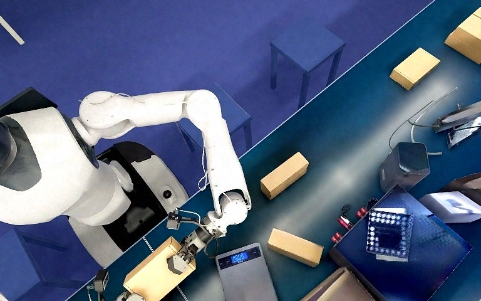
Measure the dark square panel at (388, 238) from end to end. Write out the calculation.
Physical size ≈ 14.6 cm
Opposite edges: (387, 255), (391, 212)
Size in pixels = √((391 - 387)² + (255 - 212)²) = 43 px
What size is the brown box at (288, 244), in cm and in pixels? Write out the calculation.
Physical size ≈ 18.4 cm
Opposite edges: (269, 237), (320, 257)
Size in pixels = √((320 - 269)² + (257 - 237)²) = 55 px
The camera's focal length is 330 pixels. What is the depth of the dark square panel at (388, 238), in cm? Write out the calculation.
Depth = focal length · physical size / size in pixels = 330 · 14.6 / 43 = 112.0 cm
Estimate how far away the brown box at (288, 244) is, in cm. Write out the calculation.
Depth = focal length · physical size / size in pixels = 330 · 18.4 / 55 = 110.4 cm
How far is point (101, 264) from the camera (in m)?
1.70
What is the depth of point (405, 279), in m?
1.01
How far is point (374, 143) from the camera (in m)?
1.39
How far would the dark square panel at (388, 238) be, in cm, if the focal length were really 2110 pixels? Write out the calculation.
Depth = focal length · physical size / size in pixels = 2110 · 14.6 / 43 = 716.4 cm
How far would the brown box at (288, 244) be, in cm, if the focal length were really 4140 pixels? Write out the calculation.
Depth = focal length · physical size / size in pixels = 4140 · 18.4 / 55 = 1385.0 cm
